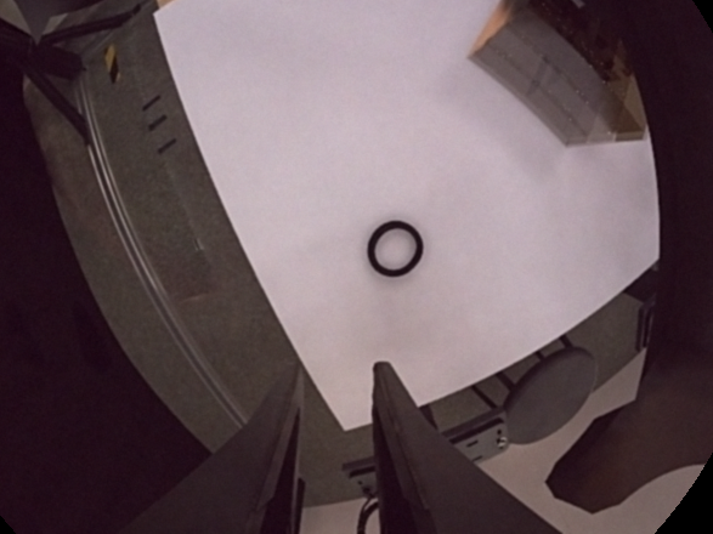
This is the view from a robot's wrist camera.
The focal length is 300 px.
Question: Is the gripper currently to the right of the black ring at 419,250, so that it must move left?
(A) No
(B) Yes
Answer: (A)

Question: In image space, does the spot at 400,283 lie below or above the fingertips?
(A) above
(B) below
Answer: (A)

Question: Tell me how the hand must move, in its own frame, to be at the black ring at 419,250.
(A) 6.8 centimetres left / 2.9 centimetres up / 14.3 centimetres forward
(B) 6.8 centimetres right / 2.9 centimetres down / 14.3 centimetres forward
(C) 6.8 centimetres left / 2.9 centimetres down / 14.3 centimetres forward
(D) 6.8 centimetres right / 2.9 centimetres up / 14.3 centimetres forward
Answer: (B)

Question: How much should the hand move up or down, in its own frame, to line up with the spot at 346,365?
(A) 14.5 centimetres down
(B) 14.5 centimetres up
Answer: (A)

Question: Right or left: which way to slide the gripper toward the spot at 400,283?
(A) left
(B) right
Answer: (B)

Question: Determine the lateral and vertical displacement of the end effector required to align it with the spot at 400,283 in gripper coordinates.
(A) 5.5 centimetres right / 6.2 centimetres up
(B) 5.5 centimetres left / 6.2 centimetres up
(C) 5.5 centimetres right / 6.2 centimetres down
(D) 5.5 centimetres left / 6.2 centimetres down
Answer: (C)

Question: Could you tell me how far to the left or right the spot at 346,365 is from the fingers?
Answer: 1.0 centimetres right

